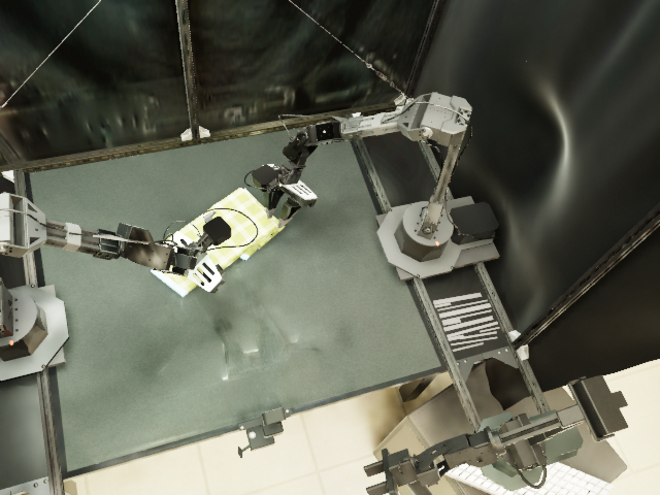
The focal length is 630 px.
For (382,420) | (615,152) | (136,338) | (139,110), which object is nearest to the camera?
(615,152)

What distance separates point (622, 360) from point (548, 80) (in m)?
0.571

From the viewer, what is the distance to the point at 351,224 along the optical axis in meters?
1.596

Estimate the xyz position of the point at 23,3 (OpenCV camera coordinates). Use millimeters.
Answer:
(-572, -455, 1176)

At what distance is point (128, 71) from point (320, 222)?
56.6 cm

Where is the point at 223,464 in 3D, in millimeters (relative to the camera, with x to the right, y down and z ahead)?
(-339, 690, 2004)

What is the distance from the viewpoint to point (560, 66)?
3.779 ft

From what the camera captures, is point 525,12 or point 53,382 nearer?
point 525,12

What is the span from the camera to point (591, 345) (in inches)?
50.33

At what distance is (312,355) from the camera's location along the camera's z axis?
1419 millimetres

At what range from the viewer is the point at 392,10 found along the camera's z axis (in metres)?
1.483

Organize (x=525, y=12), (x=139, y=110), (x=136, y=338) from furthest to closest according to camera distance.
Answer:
(x=139, y=110) > (x=136, y=338) > (x=525, y=12)

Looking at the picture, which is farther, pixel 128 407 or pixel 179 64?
pixel 179 64

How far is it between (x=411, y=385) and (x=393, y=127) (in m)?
1.055

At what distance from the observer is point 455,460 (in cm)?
107.0

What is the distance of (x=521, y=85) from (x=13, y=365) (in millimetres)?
1204

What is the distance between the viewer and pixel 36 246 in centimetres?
101.9

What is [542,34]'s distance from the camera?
3.851 feet

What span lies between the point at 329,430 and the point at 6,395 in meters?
1.083

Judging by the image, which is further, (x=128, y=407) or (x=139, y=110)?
(x=139, y=110)

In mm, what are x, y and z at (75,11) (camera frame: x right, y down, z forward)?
(-494, -458, 1226)

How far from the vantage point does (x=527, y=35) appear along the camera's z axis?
121.9 centimetres

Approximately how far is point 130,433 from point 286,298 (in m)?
0.443
